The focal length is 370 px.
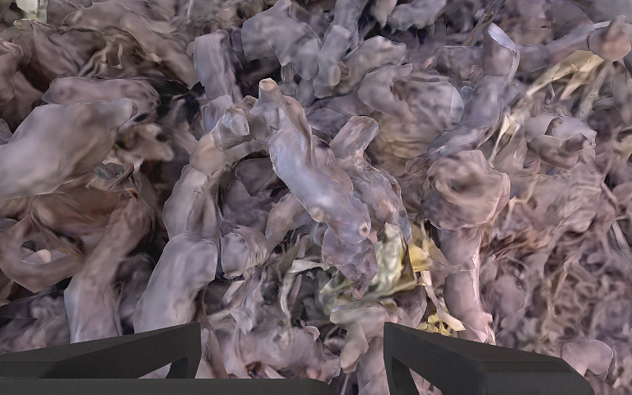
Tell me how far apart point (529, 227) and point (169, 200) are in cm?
42.6

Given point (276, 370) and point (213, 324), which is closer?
point (276, 370)

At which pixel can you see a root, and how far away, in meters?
(44, 142), 0.204 meters

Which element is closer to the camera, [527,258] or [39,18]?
[39,18]

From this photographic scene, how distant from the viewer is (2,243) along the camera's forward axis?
0.264m

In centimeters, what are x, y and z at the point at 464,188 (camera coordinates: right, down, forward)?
(13.9, -0.9, 34.6)

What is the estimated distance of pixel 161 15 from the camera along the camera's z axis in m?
0.473

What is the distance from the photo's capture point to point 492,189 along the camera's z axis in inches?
13.82

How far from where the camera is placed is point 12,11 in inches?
14.40

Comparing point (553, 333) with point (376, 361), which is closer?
point (376, 361)

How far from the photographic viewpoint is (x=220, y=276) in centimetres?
42.9

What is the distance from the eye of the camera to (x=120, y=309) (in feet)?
1.027

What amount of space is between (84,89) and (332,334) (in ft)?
1.094

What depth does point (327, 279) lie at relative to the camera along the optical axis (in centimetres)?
37.7

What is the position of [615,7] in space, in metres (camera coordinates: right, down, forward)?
(0.354, -0.224, 0.436)

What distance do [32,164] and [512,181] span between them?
453 mm

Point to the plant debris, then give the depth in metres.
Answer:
(166,54), 0.414 metres

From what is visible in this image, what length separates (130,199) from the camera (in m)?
0.353

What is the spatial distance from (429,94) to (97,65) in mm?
350
